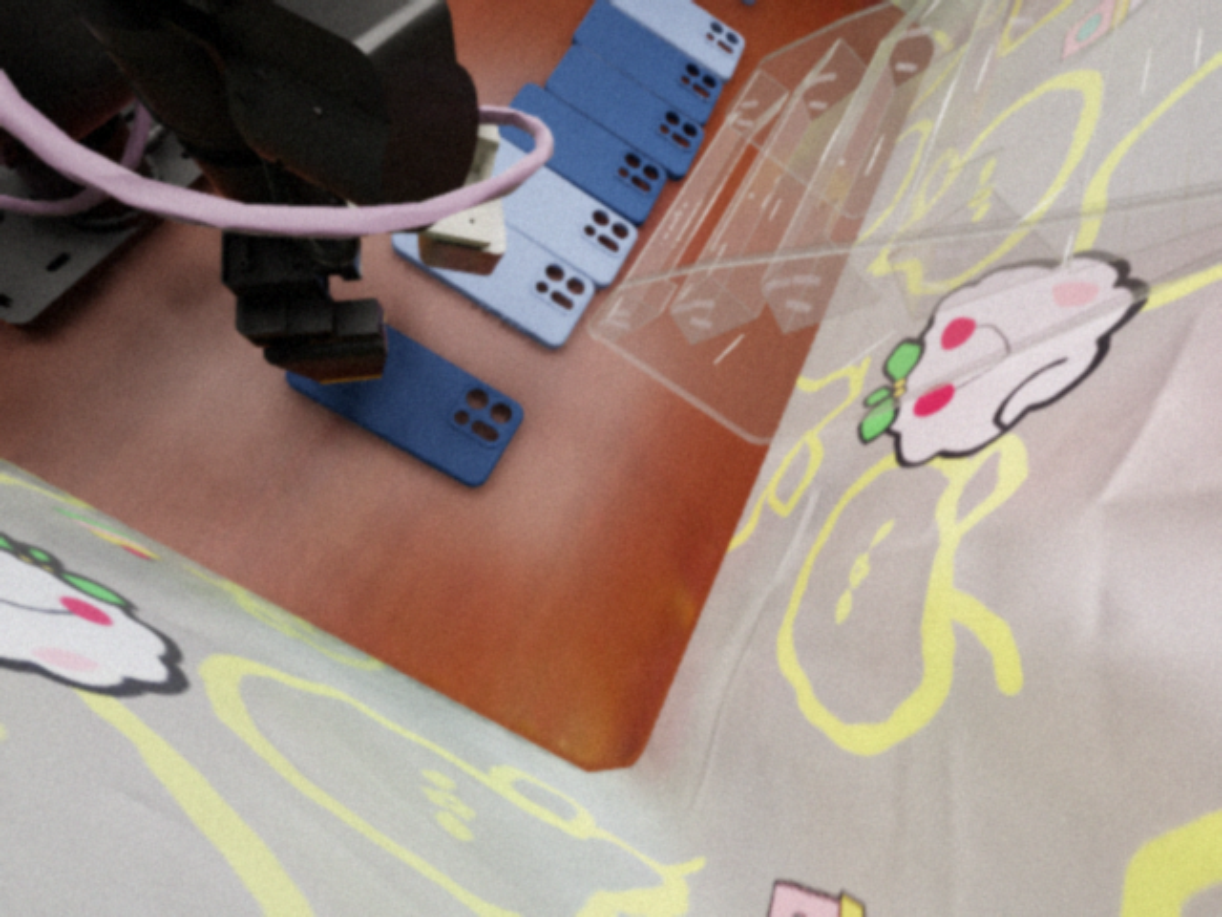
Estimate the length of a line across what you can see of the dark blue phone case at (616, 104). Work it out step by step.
Physical size ≈ 14.8 cm
Opposite edges: (559, 63), (692, 158)
Size in pixels = sqrt((692 - 559)^2 + (158 - 63)^2) = 163 px
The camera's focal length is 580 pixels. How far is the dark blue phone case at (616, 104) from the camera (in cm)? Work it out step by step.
Distance from the camera = focal length * physical size / size in pixels = 580 * 14.8 / 163 = 52.7 cm
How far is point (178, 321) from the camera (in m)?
0.375
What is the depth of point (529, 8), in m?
0.547
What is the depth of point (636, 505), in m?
0.449
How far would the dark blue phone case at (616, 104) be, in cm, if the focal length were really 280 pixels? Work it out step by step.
Distance from the camera = focal length * physical size / size in pixels = 280 * 14.8 / 163 = 25.4 cm
